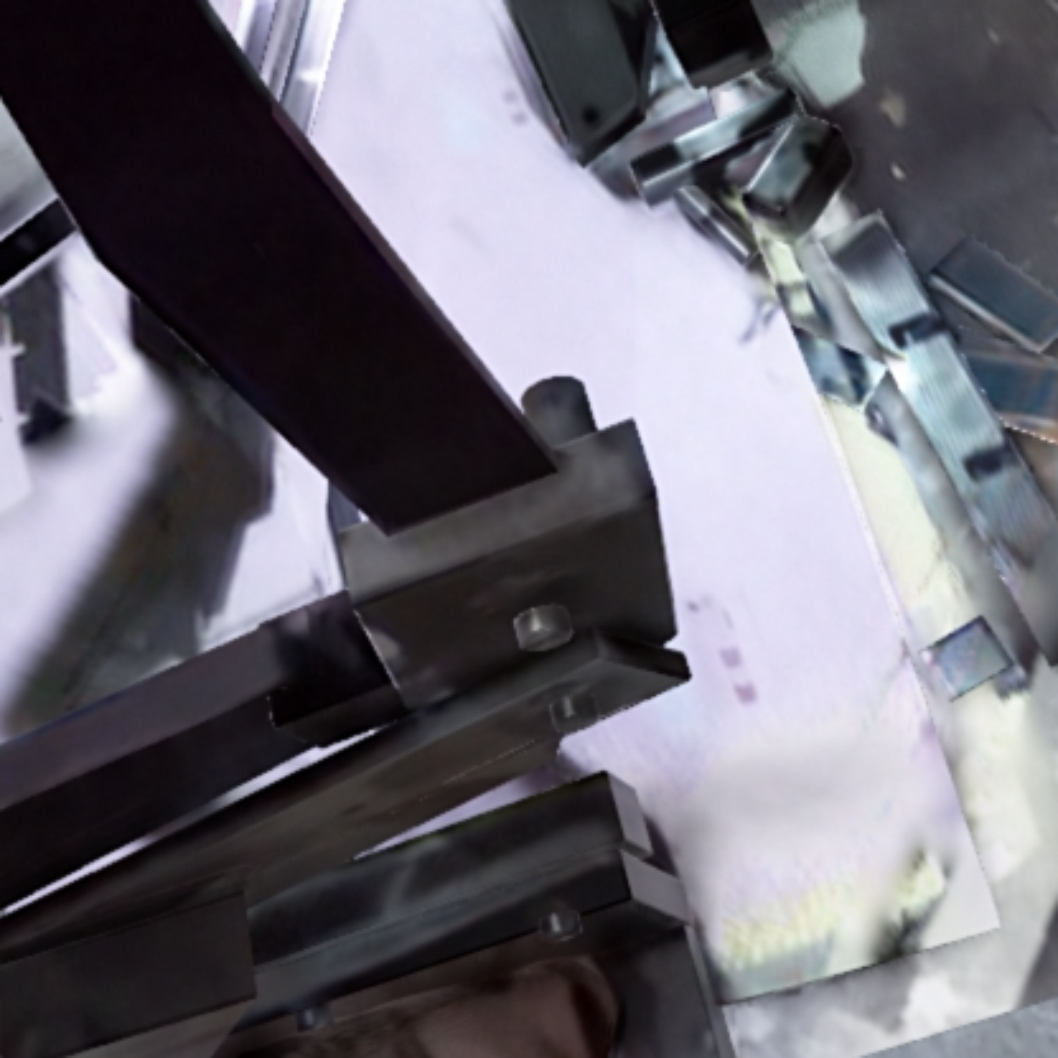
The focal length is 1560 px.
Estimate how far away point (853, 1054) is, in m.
0.488
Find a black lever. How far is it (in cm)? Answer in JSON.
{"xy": [133, 47], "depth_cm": 21.2}
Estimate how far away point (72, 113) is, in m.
0.220
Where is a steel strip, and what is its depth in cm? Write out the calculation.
Position in the image: (924, 336)
Edges: (936, 456), (1001, 421)
Size in the image = sqrt((1001 - 936)**2 + (456 - 421)**2) = 74 px
Real size ~ 2.6 cm
Depth = focal length * real size / size in the image = 1560 * 2.6 / 74 = 54.8 cm
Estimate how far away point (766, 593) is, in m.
0.561
